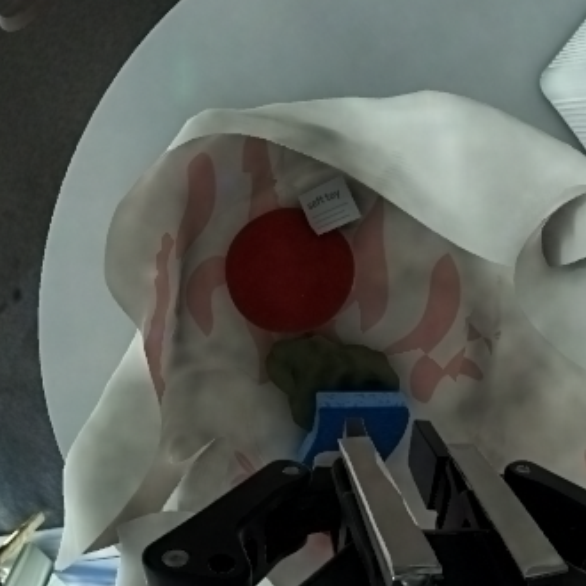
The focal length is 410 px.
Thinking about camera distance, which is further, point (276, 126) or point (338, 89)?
point (338, 89)

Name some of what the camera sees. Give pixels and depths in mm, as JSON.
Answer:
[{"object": "plush toy", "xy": [290, 277], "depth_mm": 207}]

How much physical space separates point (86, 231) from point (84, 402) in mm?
141

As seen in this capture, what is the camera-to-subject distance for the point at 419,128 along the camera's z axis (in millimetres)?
153

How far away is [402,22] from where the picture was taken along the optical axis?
228 millimetres

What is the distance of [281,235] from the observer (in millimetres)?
209

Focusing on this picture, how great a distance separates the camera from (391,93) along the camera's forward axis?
243 millimetres

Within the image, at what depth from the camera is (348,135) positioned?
175 millimetres

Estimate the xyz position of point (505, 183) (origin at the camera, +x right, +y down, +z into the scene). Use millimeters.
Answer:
(80, -44, 141)

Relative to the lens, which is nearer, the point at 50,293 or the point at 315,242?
the point at 315,242

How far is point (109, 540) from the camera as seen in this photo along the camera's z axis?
6.09 inches

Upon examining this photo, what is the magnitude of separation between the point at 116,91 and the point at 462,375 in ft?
1.06

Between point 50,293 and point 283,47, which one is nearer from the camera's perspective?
point 283,47

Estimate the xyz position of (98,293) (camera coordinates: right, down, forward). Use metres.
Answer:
(-0.140, -0.003, 0.277)

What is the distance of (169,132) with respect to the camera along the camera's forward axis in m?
0.25

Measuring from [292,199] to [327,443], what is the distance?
0.16 m

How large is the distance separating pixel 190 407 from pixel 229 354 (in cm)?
5.4

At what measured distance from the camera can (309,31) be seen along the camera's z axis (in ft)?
0.75
